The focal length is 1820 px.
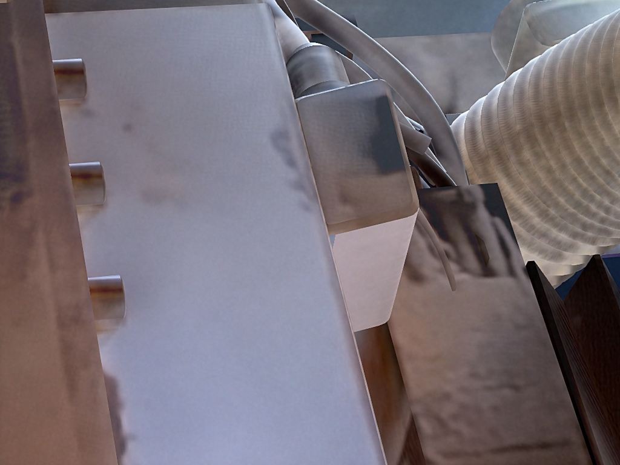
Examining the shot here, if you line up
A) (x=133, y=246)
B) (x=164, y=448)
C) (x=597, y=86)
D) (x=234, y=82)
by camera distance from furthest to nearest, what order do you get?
(x=597, y=86) > (x=234, y=82) > (x=133, y=246) > (x=164, y=448)

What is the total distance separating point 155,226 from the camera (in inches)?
17.26

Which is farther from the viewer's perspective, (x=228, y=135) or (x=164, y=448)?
(x=228, y=135)

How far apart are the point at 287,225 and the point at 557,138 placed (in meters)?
0.267

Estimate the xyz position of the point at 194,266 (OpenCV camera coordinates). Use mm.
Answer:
(-28, 8, 432)

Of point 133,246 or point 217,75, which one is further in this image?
point 217,75

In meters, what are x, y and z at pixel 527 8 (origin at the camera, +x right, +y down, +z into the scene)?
(0.109, -0.112, 0.909)

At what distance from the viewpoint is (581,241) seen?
0.718 metres

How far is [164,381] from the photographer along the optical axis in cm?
41.1

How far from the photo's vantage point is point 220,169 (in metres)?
0.452

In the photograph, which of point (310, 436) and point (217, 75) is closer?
point (310, 436)

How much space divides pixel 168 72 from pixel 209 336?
0.084 metres

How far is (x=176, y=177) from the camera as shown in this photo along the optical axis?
1.473 ft

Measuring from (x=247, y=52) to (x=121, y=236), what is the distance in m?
0.071

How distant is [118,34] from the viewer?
1.567ft

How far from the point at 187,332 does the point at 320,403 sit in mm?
35

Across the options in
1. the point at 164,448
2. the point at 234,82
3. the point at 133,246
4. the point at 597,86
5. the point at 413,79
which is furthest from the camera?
the point at 597,86

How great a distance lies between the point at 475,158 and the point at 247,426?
33.8cm

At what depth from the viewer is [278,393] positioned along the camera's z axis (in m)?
0.412

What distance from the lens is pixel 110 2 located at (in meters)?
0.488

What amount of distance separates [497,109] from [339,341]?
0.313 metres

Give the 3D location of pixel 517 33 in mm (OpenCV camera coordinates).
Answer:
(105, -100, 919)

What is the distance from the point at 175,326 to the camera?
16.56 inches
